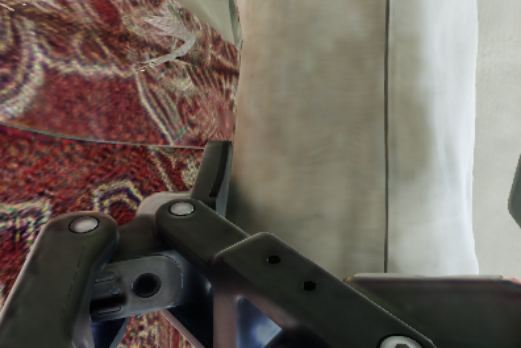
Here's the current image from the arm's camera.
Prompt: left or right of the jaws: point (129, 27)
Response: Left

Prompt: Along the direction of approach, how far does point (129, 27) lie ahead of the tips?
Response: Roughly 0.018 m

Prompt: Tell me whether point (129, 27) is above or below the gripper axis in the wrist view, and how far.
Response: Up: 0.037 m

